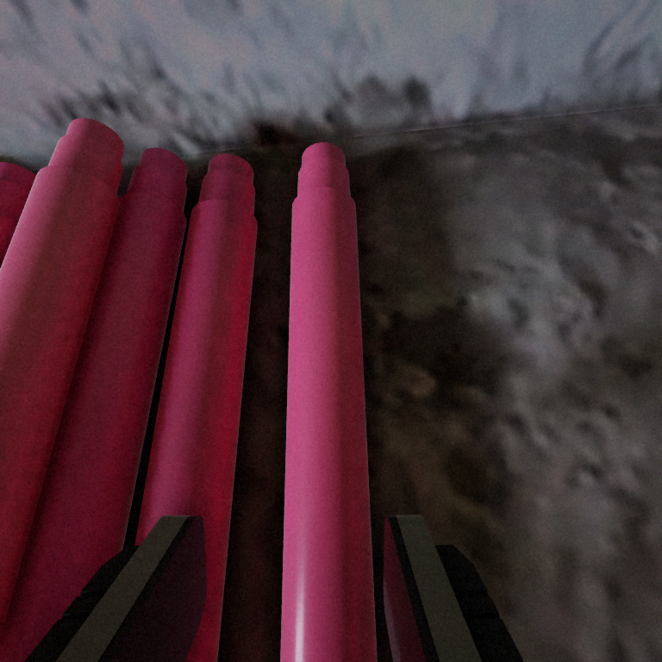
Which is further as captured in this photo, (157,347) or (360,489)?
(157,347)

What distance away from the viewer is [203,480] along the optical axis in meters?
0.105

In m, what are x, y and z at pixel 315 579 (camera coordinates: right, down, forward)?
(-0.004, 0.061, 0.095)

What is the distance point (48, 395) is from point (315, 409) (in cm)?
7.3

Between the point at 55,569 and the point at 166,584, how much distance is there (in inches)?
2.37

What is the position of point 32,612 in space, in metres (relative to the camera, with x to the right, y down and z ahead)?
(-0.072, 0.068, 0.093)

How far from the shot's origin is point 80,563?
0.099 meters

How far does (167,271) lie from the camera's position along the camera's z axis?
5.39 inches

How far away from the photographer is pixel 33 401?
101 millimetres

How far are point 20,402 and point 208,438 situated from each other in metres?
0.048

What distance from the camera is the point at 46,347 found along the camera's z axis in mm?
106

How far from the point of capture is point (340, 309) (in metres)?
0.122

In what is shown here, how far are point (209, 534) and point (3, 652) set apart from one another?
0.169 feet

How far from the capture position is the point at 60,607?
95 mm

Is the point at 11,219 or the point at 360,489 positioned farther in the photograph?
the point at 11,219

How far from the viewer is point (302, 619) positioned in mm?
93

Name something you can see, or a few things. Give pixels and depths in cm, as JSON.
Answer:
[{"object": "pink tube", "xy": [309, 619], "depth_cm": 9.2}]
